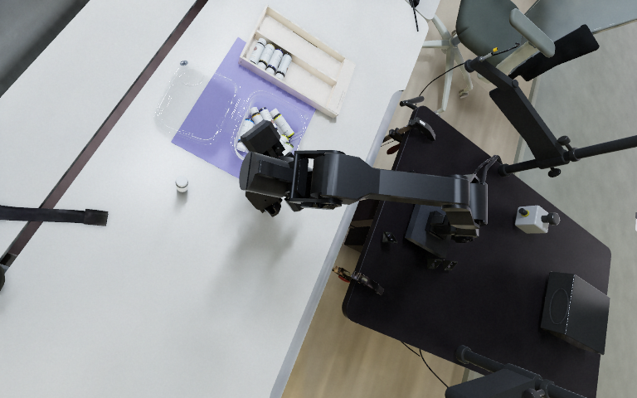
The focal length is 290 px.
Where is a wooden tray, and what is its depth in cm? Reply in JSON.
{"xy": [331, 80], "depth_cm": 80.1}
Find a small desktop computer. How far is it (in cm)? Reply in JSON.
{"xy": [587, 325], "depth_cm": 100.1}
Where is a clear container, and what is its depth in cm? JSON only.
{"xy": [211, 99], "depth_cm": 65.7}
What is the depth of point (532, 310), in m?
1.035
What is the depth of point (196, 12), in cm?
80.6
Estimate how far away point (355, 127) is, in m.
0.846
